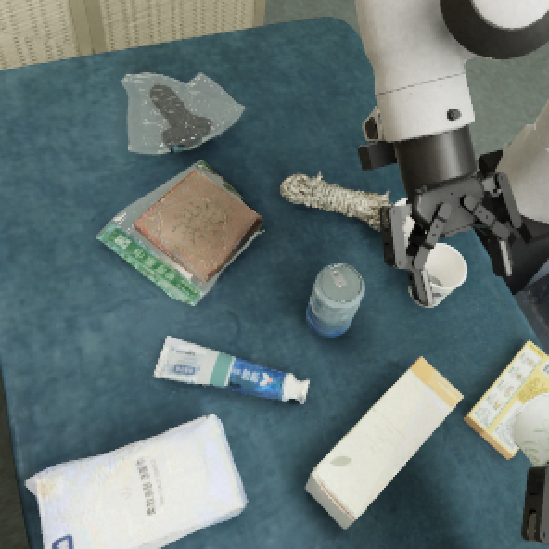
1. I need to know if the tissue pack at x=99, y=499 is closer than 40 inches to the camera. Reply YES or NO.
YES
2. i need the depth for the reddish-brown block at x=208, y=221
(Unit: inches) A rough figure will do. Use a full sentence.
The camera is separated from the reddish-brown block at x=208, y=221 by 39 inches.
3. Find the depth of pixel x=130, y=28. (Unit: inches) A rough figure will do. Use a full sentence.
From the look of it, pixel x=130, y=28 is 65 inches from the camera.
